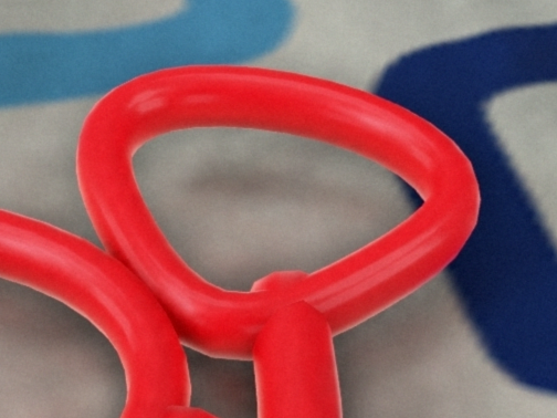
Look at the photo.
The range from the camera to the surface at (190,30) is 128 mm.
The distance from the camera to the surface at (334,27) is 128 mm.
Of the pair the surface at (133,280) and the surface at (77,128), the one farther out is the surface at (77,128).
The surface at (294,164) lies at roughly 114 mm from the camera.
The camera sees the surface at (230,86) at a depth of 104 mm.
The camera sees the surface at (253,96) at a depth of 104 mm.
